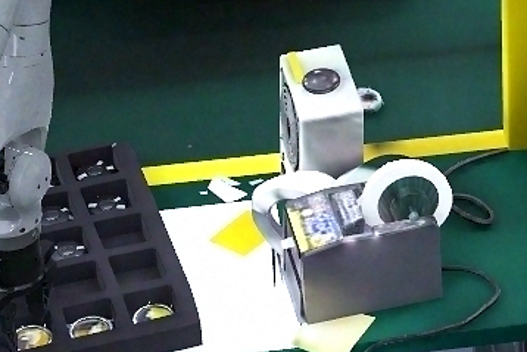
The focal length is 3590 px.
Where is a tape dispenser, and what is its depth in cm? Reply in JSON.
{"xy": [370, 251], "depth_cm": 441.9}
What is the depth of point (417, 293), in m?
4.48
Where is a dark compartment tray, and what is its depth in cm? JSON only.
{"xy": [136, 258], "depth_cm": 452.0}
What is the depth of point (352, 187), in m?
4.49
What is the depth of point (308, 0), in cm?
501.9
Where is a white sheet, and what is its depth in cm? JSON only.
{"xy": [240, 327], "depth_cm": 445.8}
